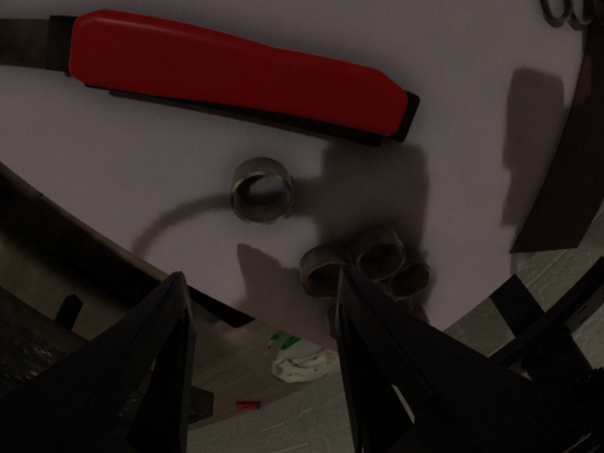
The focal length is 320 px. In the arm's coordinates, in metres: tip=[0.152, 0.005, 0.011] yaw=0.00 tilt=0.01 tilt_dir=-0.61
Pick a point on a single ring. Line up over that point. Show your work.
Single ring: pixel (276, 210)
Where the gripper would land: (257, 200)
Error right in the image: about 0.008 m
Error up in the image: about -0.001 m
Image right, in the arm's axes = (cos(yaw), sin(yaw)) = (cos(0.00), sin(0.00)) = (1.000, 0.000)
Image up, in the arm's axes = (-sin(yaw), cos(yaw)) = (0.000, 1.000)
Move = error right * image right + error up * image up = 0.008 * (1.000, 0.000) + (-0.001) * (0.000, 1.000) = (0.008, -0.001) m
Goal = tip + move = (0.152, 0.005) + (0.008, -0.001) = (0.160, 0.004) m
Distance to move = sqrt(0.008^2 + (-0.001)^2) = 0.008 m
Lined up before moving (within 0.02 m)? 0.008 < 0.02, so yes
